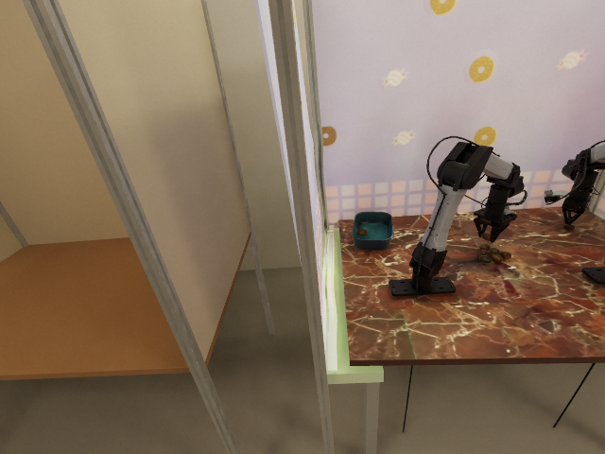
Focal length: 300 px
point (514,359) depth (from camera)	0.75 m
distance the teal storage bin at pixel (382,220) to point (136,276)	1.08 m
more remote of point (176,155) and the teal storage bin at pixel (382,220)	the teal storage bin at pixel (382,220)
point (74,132) vs point (262,81) farther	point (262,81)
3D distance between point (514,359) and point (176,155)	1.00 m
camera-to-point (136,276) distance	1.21 m
point (0,107) depth value	1.22 m
